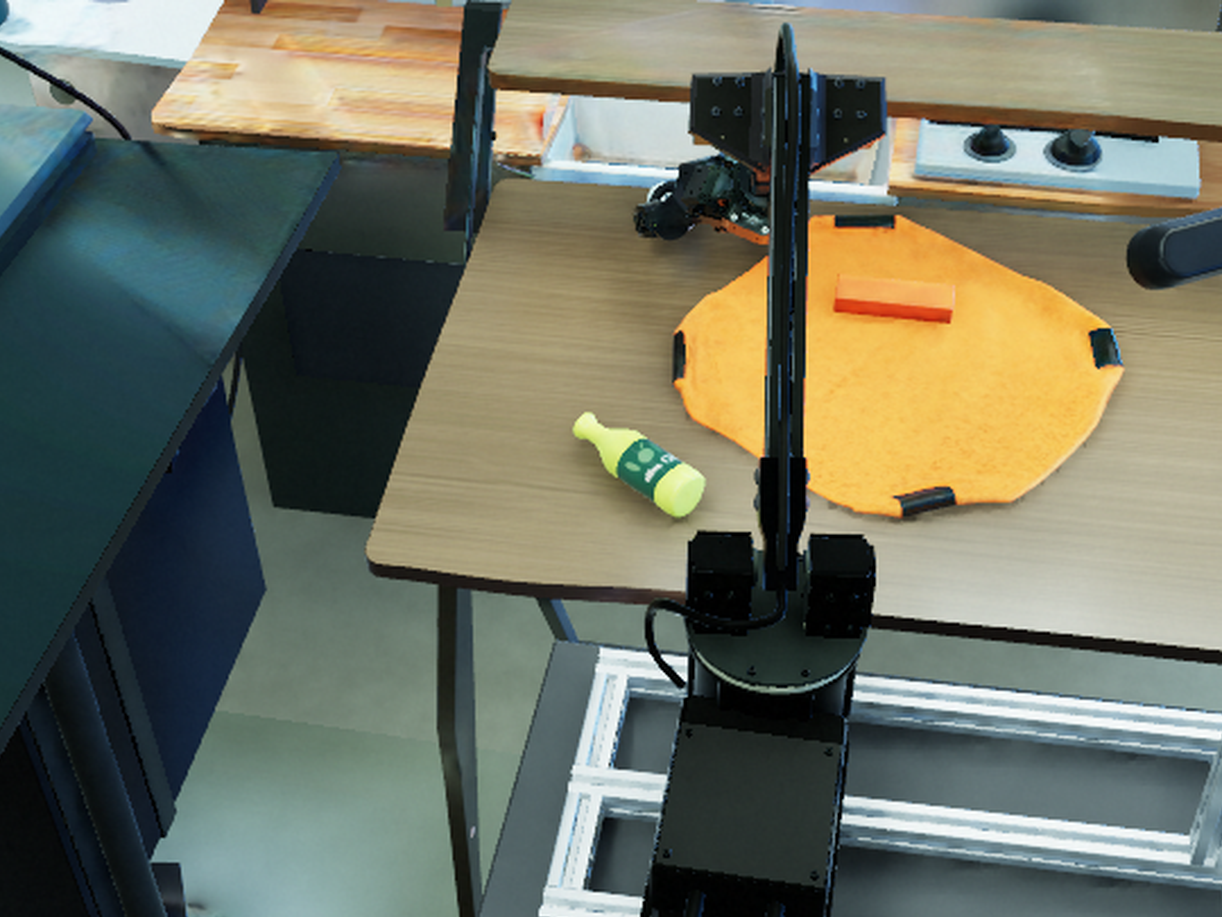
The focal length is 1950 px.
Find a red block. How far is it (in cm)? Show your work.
Pixel: (908, 293)
Endpoints: (835, 292), (952, 304)
Size in the image = √((952 − 835)² + (304 − 292)²) = 118 px
Actual size ≈ 8.5 cm
Distance = focal length × actual size / size in the image = 1950 × 8.5 / 118 = 140.5 cm
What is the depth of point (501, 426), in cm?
136.2
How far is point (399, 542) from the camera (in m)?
1.285
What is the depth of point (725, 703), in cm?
104.1
